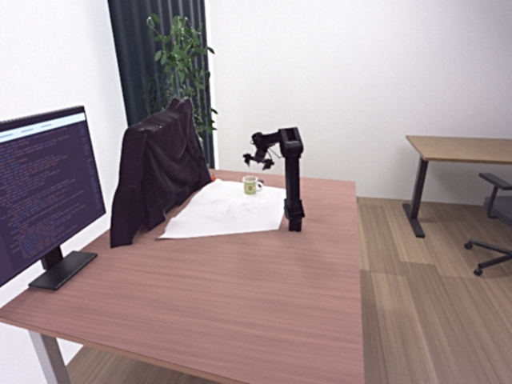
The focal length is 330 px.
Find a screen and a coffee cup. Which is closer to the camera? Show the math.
Screen: pixel (38, 181), depth ~ 108.1 cm
Coffee cup: pixel (247, 182), depth ~ 180.7 cm
Comparison: 108.1 < 180.7
Closer: screen
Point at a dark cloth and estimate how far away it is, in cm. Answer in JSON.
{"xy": [171, 175], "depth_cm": 165.9}
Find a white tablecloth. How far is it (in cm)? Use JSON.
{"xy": [215, 198], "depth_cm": 175.8}
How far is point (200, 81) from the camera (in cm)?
238.2
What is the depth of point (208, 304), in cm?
104.6
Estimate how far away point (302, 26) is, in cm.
313.8
